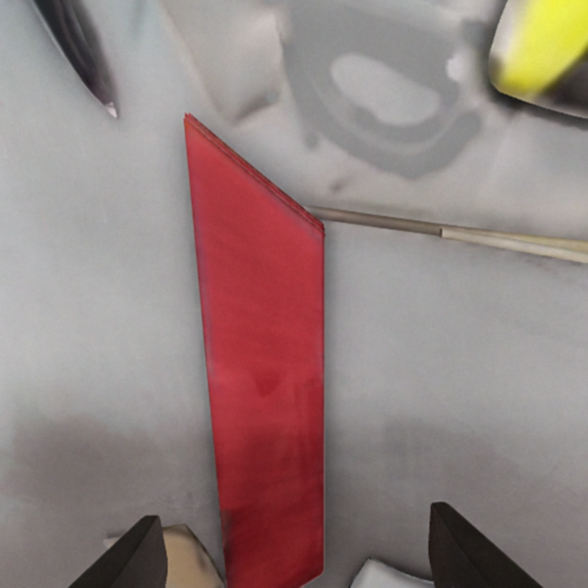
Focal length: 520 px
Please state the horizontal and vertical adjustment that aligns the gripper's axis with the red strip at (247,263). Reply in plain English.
Needs 12 mm left and 41 mm up to point at the red strip at (247,263).
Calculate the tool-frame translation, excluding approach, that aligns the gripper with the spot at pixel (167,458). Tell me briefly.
Go 42 mm left and 30 mm down.
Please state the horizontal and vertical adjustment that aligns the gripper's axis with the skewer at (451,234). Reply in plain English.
Needs 41 mm right and 48 mm up to point at the skewer at (451,234).
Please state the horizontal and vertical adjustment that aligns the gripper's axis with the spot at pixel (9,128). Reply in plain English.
Needs 73 mm left and 74 mm up to point at the spot at pixel (9,128).
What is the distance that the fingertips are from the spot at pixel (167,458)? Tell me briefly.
Around 79 mm, I'd say.
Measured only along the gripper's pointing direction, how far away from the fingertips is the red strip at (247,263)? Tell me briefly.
That'd be 48 mm.
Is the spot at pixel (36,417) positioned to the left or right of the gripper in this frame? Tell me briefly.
Left, as far as I can tell.
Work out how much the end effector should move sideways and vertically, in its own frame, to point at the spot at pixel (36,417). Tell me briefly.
Go 82 mm left and 14 mm down.
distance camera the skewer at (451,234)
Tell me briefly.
135 mm from the camera.
